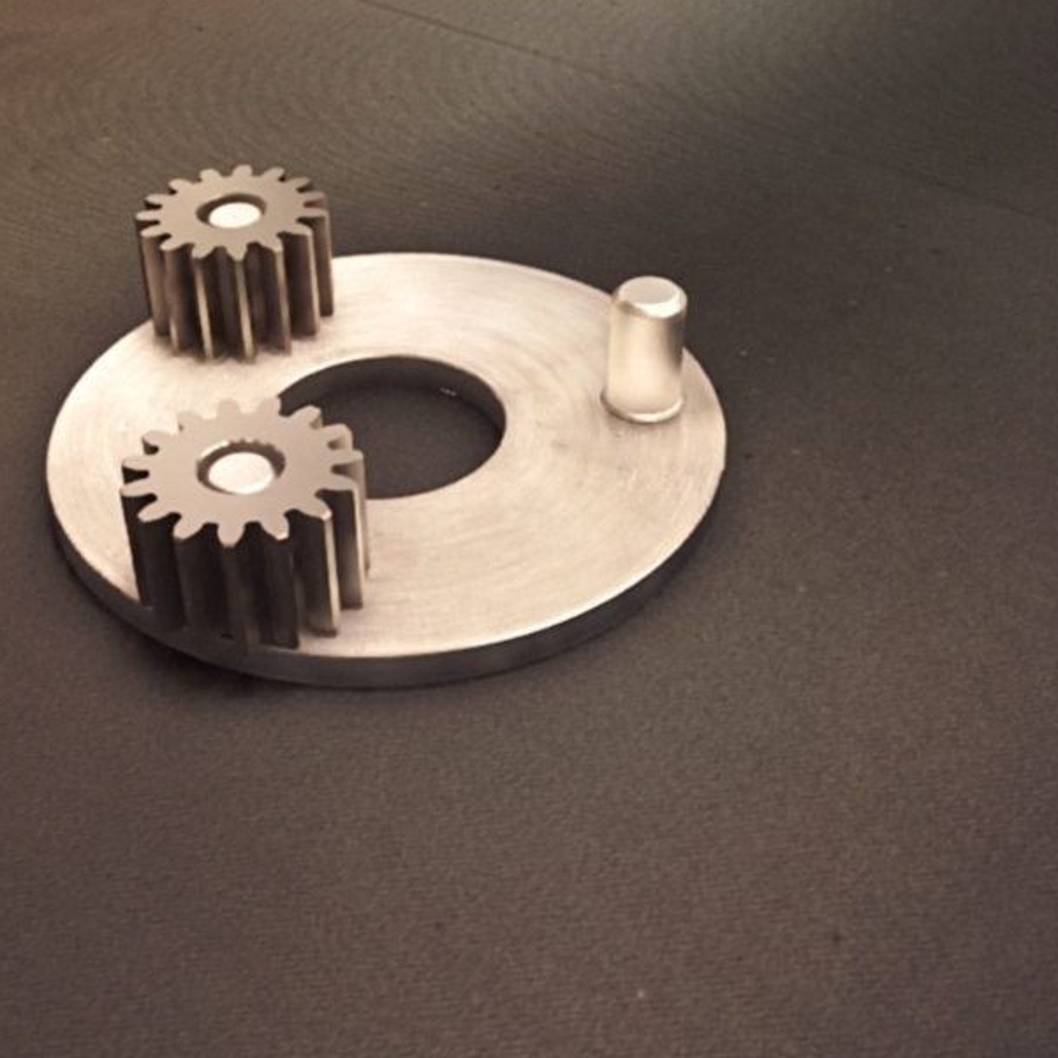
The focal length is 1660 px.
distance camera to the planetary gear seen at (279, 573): 27.5 centimeters.
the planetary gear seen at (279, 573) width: 4.2 centimeters.
